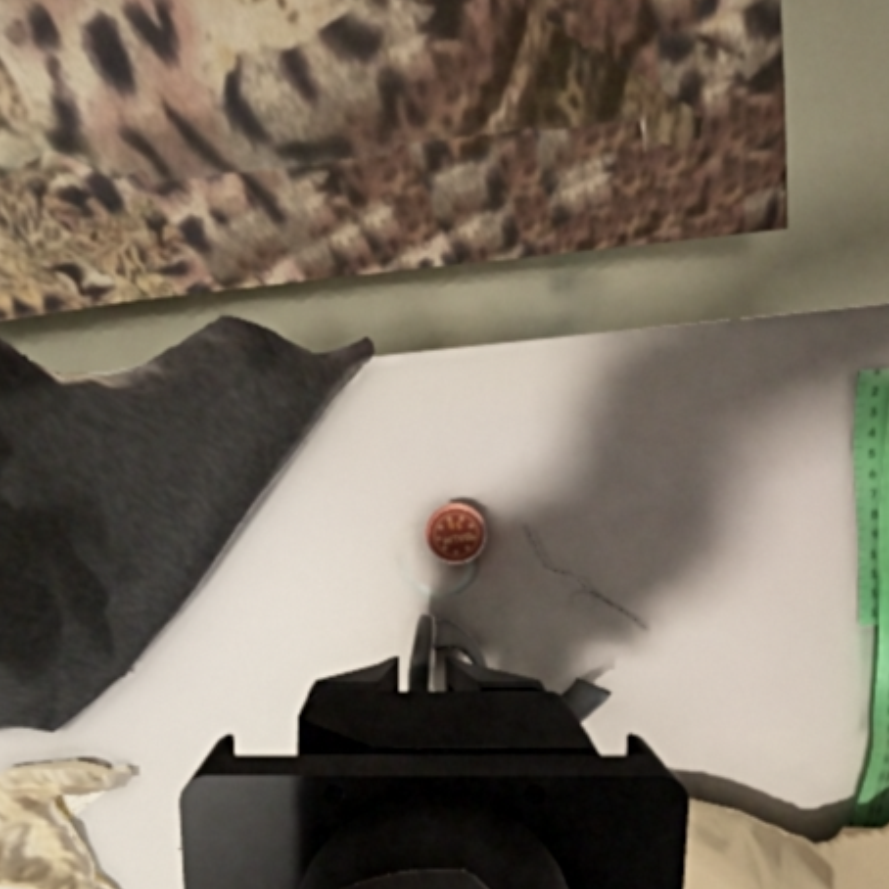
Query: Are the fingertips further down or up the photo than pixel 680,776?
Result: up
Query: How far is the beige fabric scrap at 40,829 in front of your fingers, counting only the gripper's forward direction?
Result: about 2.4 cm
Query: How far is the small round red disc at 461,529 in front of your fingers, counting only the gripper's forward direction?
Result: about 1.1 cm
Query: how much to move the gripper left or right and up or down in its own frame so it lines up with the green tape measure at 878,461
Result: right by 21.8 cm; up by 9.7 cm
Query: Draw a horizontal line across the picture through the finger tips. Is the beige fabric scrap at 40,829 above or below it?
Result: below
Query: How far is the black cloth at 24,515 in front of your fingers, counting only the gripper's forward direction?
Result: about 1.3 cm
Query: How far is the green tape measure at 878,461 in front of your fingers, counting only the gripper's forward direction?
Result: about 1.4 cm
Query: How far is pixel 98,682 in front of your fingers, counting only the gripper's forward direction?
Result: about 2.4 cm
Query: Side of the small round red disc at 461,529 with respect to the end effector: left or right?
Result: right
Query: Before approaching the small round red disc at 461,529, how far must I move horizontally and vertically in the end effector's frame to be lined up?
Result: right by 1.9 cm; up by 6.4 cm
